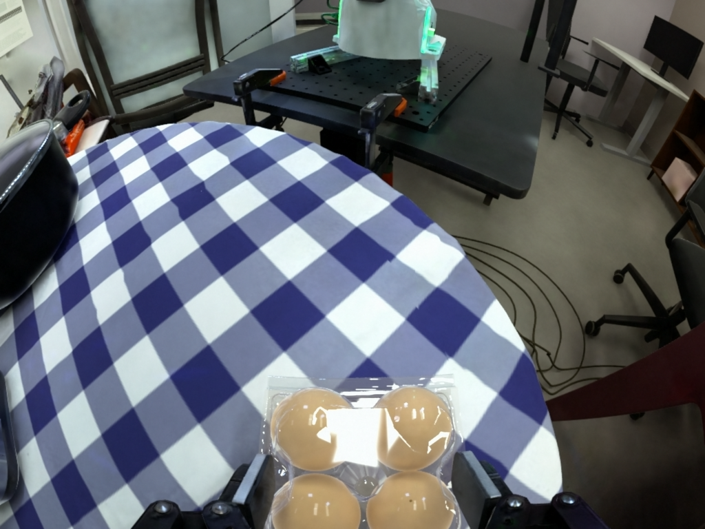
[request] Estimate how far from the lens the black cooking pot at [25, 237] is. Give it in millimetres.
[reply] 198 millimetres
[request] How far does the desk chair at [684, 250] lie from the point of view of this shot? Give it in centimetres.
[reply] 65.3 centimetres
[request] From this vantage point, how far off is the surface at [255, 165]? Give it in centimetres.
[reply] 33.0 centimetres
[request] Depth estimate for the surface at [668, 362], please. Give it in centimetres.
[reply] 38.2 centimetres
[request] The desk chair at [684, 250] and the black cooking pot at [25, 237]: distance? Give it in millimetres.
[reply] 1516 millimetres
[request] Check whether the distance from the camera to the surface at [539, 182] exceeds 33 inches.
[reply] yes
